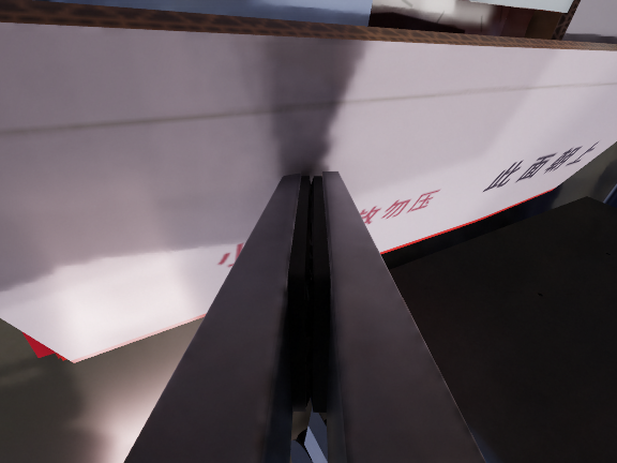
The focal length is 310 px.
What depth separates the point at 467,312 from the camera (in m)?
0.291

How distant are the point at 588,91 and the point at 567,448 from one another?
0.713 feet

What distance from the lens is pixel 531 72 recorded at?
0.088 metres

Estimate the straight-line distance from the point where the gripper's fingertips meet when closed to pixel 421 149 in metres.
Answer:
0.041

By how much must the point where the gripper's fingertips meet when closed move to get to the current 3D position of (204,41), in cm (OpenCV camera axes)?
(-1.4, -2.2, -4.0)

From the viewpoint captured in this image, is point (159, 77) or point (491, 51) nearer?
point (159, 77)

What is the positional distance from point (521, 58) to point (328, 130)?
57mm

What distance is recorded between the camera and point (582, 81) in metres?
0.111

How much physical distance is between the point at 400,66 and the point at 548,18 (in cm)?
24.7

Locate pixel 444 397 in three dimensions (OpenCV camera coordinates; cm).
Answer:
(0.9, 1.1, 2.1)

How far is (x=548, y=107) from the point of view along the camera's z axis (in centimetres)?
11.4

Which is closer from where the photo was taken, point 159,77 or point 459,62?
point 159,77

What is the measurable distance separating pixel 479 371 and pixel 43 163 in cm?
28.6

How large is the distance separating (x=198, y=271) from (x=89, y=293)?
0.026 m

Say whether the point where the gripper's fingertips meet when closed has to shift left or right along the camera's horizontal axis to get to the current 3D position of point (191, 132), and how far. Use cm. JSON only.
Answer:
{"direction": "left", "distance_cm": 2.0}

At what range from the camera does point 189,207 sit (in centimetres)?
6.3

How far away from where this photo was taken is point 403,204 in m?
0.119

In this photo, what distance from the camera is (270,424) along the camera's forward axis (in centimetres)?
2.1

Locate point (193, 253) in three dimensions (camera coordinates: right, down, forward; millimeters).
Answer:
(-30, 6, 78)

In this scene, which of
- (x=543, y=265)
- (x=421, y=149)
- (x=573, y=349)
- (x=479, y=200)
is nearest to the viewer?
(x=421, y=149)

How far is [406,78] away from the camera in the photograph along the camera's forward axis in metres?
0.064

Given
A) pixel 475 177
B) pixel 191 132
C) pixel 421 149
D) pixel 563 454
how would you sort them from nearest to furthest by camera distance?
pixel 191 132, pixel 421 149, pixel 475 177, pixel 563 454

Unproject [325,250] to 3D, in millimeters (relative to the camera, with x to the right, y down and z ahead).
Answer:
(2, 2, 41)

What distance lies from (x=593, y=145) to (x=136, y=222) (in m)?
0.241

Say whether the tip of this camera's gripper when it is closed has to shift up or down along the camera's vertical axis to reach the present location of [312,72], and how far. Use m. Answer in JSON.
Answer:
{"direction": "up", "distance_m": 0.024}

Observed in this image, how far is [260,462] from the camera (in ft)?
0.058

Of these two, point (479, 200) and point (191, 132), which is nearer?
point (191, 132)
